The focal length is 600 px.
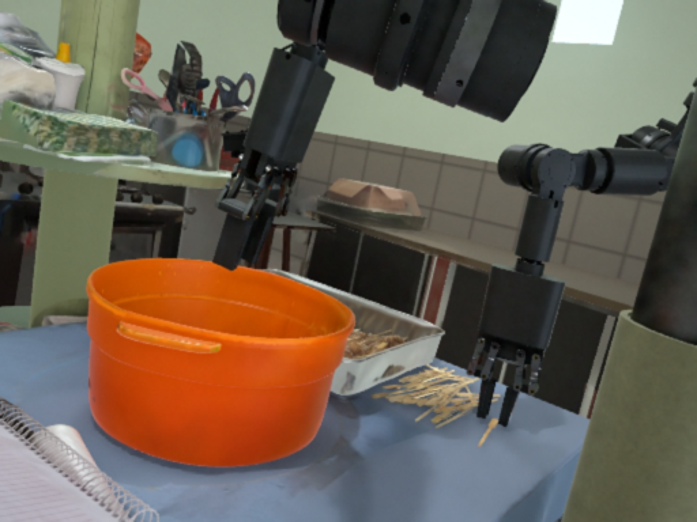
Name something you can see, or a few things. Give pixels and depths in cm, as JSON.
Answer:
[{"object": "spiral notebook", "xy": [38, 480], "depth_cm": 43.8}, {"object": "transparent utensil container", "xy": [187, 143], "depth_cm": 96.2}, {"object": "orange bowl", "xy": [229, 373], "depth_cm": 55.7}, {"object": "dark kitchen utensil", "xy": [187, 87], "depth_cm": 92.6}]

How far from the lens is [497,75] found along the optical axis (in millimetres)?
302

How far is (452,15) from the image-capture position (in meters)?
0.296

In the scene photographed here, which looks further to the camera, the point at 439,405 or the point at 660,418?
the point at 439,405

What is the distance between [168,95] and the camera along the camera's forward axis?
0.973 m

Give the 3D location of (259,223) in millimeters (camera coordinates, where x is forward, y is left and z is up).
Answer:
(632, 94, 40)

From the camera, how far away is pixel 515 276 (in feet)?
2.591

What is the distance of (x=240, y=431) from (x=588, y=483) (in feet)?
1.110

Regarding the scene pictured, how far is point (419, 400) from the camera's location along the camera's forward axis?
853mm

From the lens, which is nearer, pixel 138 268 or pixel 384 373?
pixel 138 268

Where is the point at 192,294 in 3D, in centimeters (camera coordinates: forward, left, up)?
(81.6, 21.3, -4.6)

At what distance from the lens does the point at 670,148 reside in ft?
2.980

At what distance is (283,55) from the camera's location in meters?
0.532

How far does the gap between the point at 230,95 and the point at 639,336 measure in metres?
0.726

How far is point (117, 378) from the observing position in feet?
1.905

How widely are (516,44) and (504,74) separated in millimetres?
15

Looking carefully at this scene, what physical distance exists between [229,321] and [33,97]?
39.1 cm

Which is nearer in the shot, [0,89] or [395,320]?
[0,89]
